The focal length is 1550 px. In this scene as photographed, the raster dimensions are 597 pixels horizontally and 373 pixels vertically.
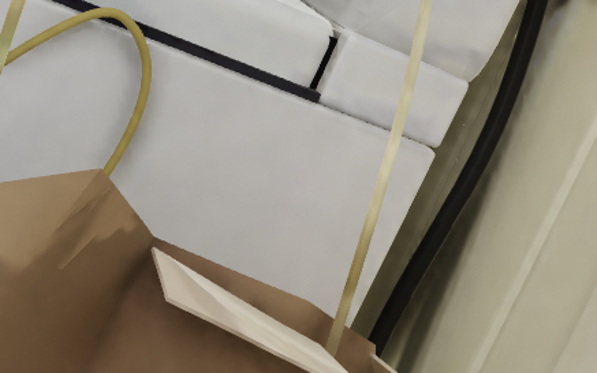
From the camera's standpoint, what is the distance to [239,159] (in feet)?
1.966

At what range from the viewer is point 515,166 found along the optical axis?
65.3cm

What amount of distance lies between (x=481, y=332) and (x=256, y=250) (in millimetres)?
101

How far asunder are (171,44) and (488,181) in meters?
0.163

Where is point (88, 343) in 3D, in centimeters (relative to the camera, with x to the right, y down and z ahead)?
(-4.1, 3.0, 29.9)

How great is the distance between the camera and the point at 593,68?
627 mm

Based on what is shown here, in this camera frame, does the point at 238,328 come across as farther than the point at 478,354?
No

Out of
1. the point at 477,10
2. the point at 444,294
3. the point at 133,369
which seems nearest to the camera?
the point at 133,369

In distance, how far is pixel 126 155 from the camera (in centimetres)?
58.3

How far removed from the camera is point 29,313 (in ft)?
0.891

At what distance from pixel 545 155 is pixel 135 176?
0.558ft

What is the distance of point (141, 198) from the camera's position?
1.939ft

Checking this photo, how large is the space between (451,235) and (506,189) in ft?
0.123

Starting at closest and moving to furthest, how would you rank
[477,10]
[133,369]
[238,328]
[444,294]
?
[238,328]
[133,369]
[477,10]
[444,294]

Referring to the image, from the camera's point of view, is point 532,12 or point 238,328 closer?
point 238,328

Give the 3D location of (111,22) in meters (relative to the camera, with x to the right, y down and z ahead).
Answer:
(-0.069, -0.060, 0.568)

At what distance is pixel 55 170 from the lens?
575 mm

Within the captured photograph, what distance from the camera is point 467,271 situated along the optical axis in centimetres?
66.0

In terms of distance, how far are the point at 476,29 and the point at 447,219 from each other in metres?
0.086

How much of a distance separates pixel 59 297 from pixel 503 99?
398 mm

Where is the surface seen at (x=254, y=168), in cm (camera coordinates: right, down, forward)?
(-1.7, -0.7, 60.3)

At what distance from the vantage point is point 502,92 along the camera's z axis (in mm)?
651
